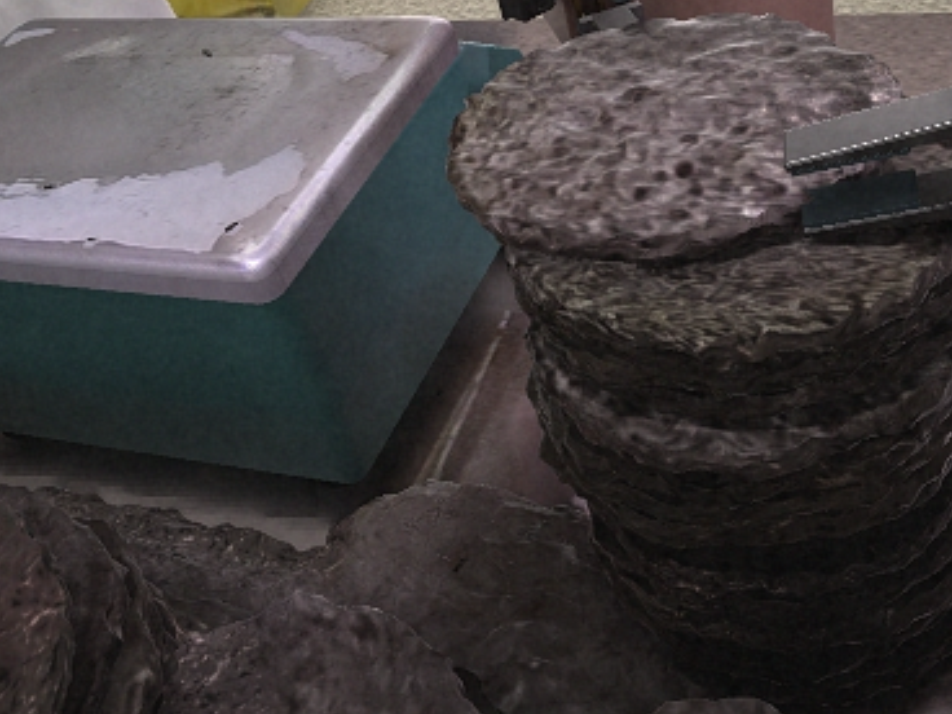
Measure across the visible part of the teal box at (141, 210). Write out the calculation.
Actual size ≈ 27.0 cm
Opposite edges: (105, 447), (172, 18)
Apparent size = sqrt((172 - 105)^2 + (447 - 18)^2) = 434 px
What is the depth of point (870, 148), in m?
0.433
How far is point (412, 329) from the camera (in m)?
0.710
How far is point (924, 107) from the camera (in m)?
0.435
